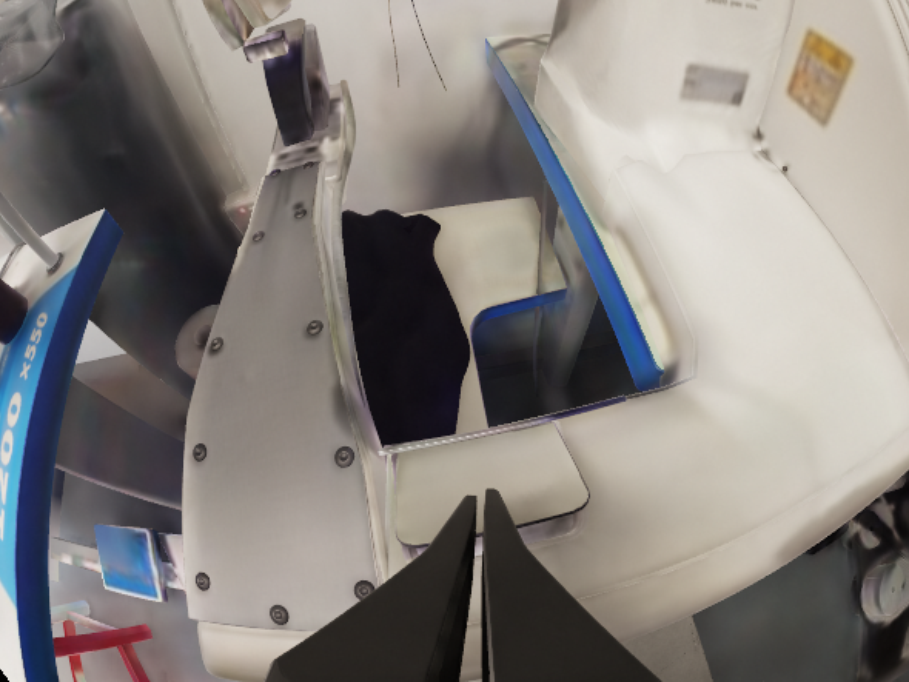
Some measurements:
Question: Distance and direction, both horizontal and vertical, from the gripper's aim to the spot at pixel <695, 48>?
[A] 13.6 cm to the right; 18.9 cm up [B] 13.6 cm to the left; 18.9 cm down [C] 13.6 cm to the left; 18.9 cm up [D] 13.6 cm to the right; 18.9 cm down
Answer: [A]

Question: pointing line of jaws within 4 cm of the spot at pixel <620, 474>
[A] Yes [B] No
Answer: [B]

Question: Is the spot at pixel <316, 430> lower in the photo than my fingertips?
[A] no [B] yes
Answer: [A]

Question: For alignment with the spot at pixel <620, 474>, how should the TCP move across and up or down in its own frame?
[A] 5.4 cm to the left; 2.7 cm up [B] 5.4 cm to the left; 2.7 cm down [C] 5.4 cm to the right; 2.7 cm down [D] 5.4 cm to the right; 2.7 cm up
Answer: [C]

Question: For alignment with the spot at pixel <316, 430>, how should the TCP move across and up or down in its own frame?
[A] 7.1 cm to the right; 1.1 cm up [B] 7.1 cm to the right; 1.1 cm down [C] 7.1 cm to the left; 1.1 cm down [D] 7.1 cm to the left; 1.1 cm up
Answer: [C]

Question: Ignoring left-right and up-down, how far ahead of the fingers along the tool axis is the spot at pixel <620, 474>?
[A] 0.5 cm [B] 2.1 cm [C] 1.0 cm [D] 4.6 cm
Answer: [D]

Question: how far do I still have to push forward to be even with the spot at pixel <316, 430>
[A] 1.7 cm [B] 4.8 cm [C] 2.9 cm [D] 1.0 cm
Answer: [B]

